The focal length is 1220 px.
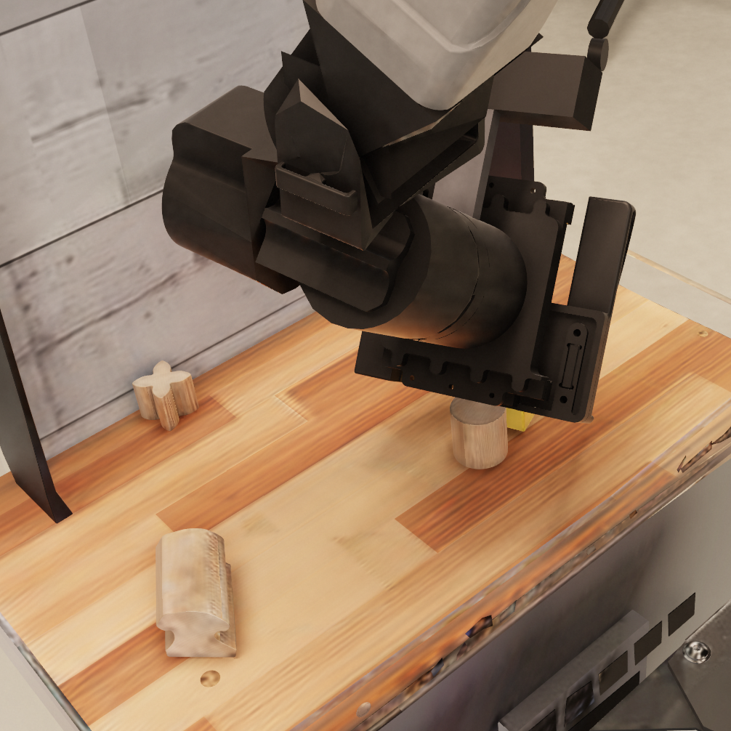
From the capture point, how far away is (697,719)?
451mm

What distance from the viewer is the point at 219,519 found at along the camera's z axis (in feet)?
2.004

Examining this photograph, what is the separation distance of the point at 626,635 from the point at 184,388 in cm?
27.2

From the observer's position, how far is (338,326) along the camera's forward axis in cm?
72.7

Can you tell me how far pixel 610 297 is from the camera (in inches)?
21.20

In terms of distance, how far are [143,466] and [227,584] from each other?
109 millimetres

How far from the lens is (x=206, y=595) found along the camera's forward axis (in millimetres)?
532

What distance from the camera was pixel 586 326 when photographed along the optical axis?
0.538 meters

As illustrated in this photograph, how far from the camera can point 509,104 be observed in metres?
0.506

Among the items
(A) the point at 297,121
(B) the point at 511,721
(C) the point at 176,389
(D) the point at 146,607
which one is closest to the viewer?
(A) the point at 297,121

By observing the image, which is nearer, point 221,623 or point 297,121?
point 297,121

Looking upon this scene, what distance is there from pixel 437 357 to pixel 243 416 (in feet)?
0.529

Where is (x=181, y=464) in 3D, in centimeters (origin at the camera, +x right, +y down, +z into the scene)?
(-9.8, 5.3, 64.6)

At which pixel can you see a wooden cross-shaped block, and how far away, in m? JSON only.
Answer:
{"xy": [157, 400], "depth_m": 0.656}

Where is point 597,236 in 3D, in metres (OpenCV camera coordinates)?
(0.103, -0.057, 0.543)

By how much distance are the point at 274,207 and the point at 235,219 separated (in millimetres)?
20

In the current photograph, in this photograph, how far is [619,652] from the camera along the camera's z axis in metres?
0.650

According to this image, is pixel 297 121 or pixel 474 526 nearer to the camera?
pixel 297 121
